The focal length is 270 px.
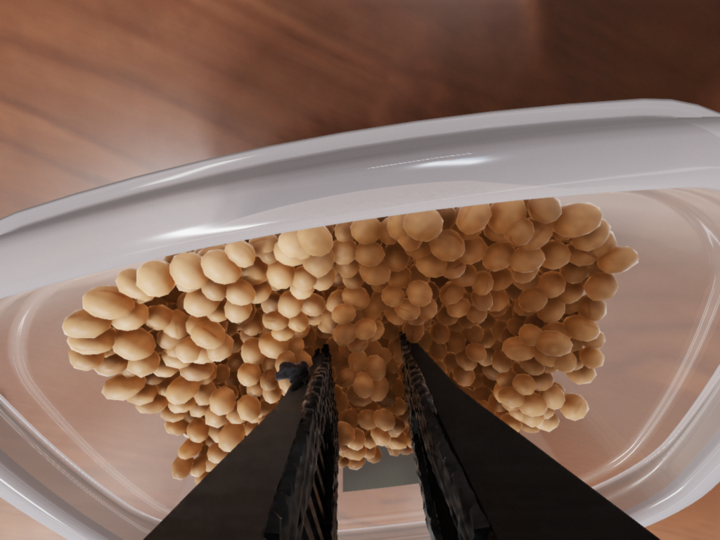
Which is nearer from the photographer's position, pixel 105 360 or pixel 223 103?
pixel 105 360

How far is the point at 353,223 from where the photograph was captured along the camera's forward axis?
65 mm

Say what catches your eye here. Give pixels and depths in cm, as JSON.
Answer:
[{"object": "soybean handful", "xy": [590, 237], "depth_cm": 5.9}]

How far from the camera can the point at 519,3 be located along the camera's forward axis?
8.1cm

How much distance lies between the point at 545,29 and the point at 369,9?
0.055 m

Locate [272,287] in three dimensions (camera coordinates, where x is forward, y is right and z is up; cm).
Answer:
(7.1, -2.3, -0.4)

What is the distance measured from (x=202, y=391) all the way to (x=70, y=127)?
10.0cm

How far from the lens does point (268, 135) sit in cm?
9.6

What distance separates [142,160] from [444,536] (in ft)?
0.481

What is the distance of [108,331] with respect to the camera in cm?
6.3

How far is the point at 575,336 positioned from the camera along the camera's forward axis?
7.4 centimetres

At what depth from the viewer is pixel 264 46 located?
0.277 feet

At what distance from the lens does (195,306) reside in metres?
0.063

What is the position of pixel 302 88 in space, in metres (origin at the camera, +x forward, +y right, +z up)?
(0.090, -0.019, 0.060)

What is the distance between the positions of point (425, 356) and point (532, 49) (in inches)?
4.01

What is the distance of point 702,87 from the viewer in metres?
0.093
